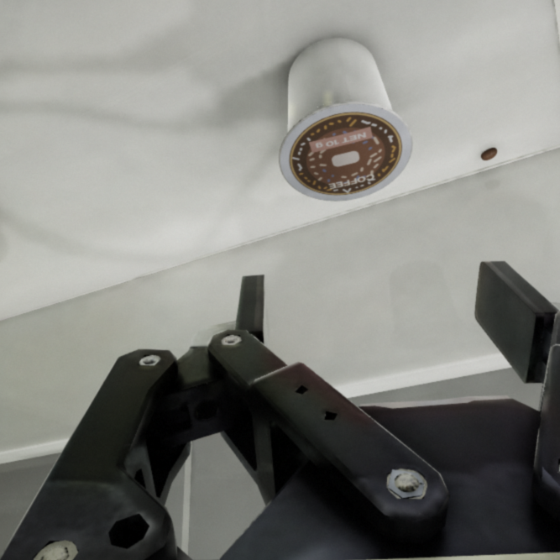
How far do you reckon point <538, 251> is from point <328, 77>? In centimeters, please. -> 13.0 cm
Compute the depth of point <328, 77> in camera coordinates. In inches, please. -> 7.0 in
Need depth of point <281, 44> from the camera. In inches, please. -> 7.6 in
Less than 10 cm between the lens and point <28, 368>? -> no
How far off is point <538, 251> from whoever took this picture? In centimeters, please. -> 22.8 cm
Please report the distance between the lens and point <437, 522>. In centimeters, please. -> 6.8 cm
